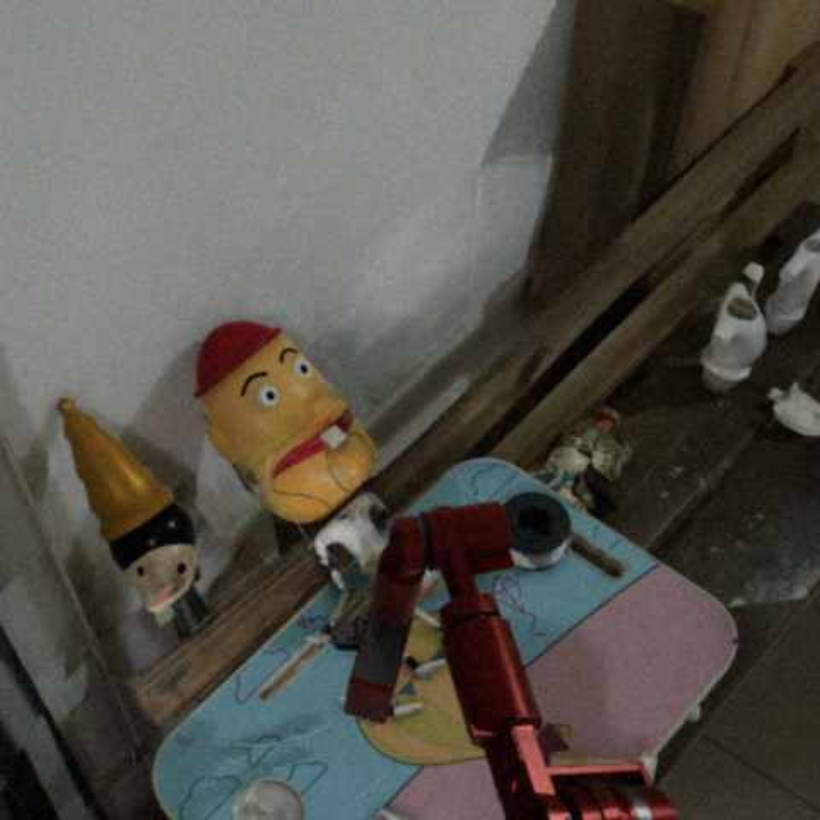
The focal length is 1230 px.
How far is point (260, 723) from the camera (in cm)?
137.1
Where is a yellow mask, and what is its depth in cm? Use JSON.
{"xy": [269, 436], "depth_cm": 141.3}
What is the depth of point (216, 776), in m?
1.337
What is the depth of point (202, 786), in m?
1.331
